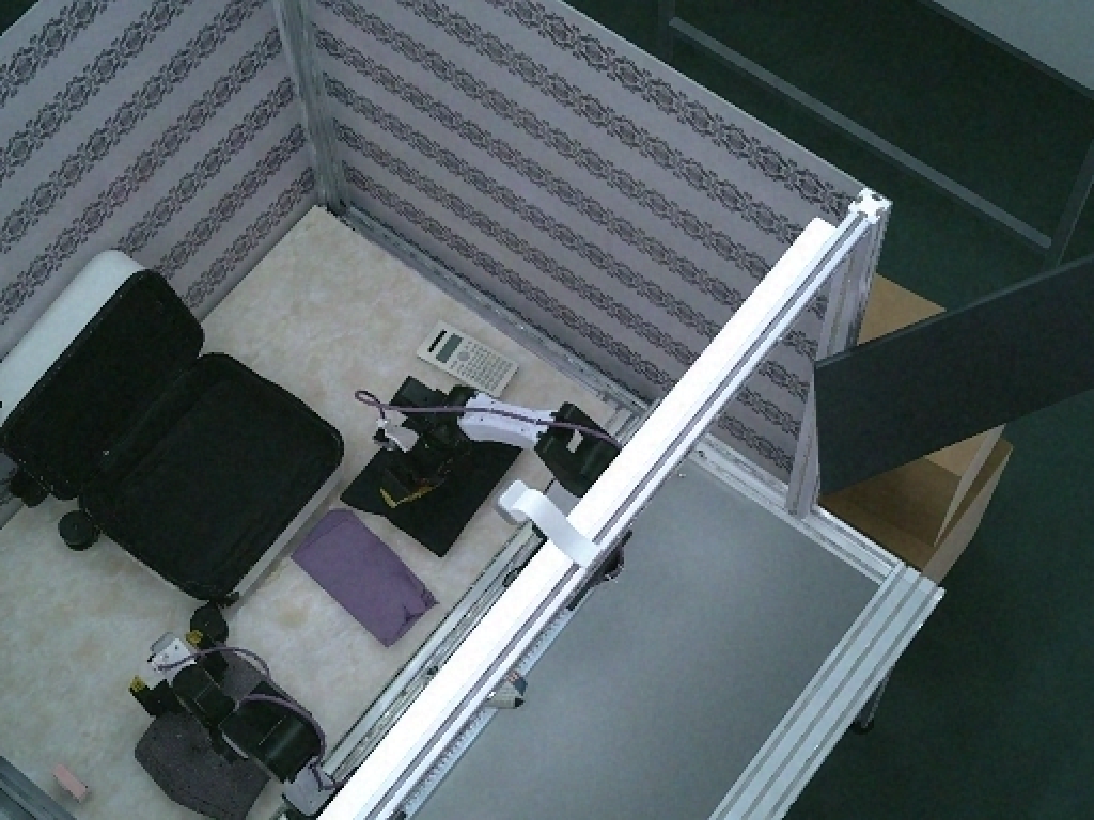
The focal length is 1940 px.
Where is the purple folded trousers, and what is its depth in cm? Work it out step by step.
Location: (347, 543)
Edges: (313, 527), (415, 623)
Apparent span = √((415 - 313)² + (623 - 527)²) = 140 px
Real span ≈ 24.6 cm
Depth = focal length × real span / apparent span = 1940 × 24.6 / 140 = 340.9 cm
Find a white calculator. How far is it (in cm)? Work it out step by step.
Location: (486, 368)
Edges: (426, 337), (509, 382)
Apparent span = √((509 - 426)² + (382 - 337)²) = 94 px
Real span ≈ 17.2 cm
Depth = focal length × real span / apparent span = 1940 × 17.2 / 94 = 355.0 cm
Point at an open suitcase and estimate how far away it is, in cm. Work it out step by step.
Location: (146, 426)
Edges: (25, 334), (277, 553)
Apparent span = √((277 - 25)² + (553 - 334)²) = 334 px
Real span ≈ 53.5 cm
Depth = focal length × real span / apparent span = 1940 × 53.5 / 334 = 310.7 cm
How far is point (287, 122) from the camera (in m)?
3.36
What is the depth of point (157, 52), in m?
2.92
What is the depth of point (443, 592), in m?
3.24
